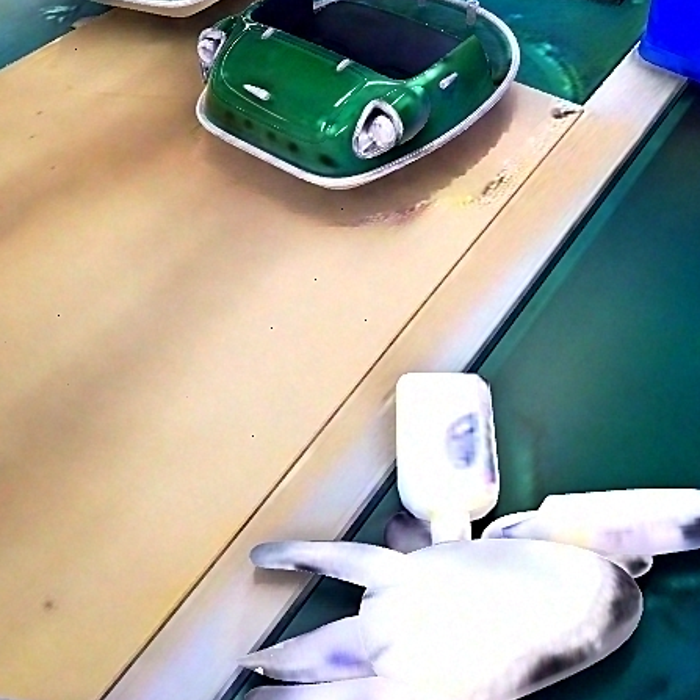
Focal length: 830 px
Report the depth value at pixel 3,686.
0.264 meters
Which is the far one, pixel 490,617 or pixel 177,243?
pixel 177,243
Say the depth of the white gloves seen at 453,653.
0.259 meters
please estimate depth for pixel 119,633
0.275 meters
